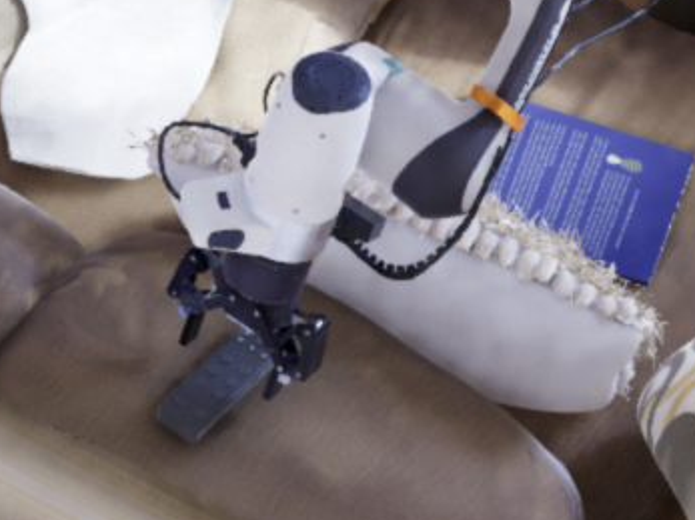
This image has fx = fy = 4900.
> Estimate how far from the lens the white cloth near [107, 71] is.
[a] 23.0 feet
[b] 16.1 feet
b
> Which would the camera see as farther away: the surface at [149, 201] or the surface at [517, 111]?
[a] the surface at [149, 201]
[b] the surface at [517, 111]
a
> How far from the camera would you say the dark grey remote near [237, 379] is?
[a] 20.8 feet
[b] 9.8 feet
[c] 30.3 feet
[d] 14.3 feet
d
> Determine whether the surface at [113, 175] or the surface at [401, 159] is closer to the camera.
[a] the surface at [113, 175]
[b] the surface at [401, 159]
b
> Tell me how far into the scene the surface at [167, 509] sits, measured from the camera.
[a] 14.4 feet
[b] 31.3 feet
a
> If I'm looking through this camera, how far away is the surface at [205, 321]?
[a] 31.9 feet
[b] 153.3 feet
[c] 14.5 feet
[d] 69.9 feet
c
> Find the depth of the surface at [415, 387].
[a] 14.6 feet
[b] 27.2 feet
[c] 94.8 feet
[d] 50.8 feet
a
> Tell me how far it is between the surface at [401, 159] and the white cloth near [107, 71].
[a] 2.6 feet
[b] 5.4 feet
a
